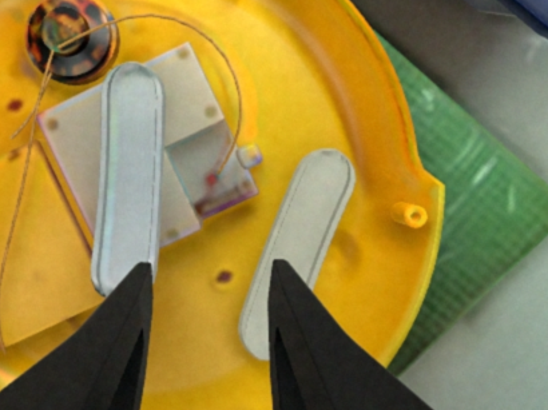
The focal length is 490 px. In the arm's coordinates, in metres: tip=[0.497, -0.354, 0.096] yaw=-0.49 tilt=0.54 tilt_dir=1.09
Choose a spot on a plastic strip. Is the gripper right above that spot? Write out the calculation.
Plastic strip: pixel (124, 184)
Going straight down, the gripper lands at: (213, 239)
Error right in the image ~ -0.030 m
Error up in the image ~ 0.019 m
Image right, in the arm's axes = (cos(yaw), sin(yaw)) = (cos(-0.49), sin(-0.49)) = (0.882, -0.471)
Image up, in the arm's axes = (-sin(yaw), cos(yaw)) = (0.471, 0.882)
Move = error right * image right + error up * image up = -0.030 * (0.882, -0.471) + 0.019 * (0.471, 0.882) = (-0.018, 0.031) m
Target = tip + move = (0.497, -0.354) + (-0.018, 0.031) = (0.479, -0.323) m
Distance to move = sqrt((-0.018)**2 + 0.031**2) = 0.036 m
Lined up (within 0.02 m)? 0.036 >= 0.02, so no
